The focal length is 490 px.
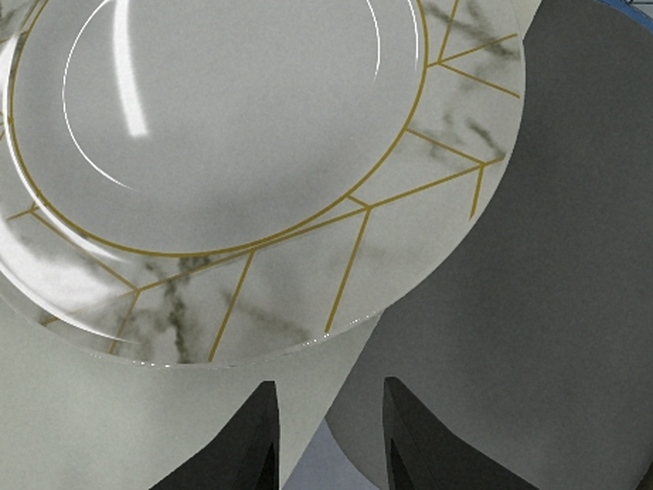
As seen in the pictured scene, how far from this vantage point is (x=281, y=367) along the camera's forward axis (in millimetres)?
185

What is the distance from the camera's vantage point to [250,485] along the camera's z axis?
0.240 feet

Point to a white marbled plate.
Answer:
(306, 153)

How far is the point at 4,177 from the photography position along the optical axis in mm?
165

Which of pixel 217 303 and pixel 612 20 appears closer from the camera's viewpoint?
pixel 217 303

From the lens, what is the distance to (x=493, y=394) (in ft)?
1.332

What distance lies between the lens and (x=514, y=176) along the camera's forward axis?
448 millimetres

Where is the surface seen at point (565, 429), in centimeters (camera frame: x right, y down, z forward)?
(23.1, 17.8, 40.5)

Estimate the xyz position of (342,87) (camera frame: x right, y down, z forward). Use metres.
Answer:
(0.006, -0.061, 0.181)

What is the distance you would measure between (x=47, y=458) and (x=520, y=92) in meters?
0.248

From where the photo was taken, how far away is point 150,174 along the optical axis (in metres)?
0.175

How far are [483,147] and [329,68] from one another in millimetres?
68

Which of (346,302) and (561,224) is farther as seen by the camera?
(561,224)

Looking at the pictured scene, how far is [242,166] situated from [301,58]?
0.051m

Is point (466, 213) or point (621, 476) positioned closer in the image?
point (466, 213)

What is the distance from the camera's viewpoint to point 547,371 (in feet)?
1.359

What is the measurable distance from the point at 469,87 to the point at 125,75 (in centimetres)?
13.9

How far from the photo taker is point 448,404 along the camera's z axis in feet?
1.319
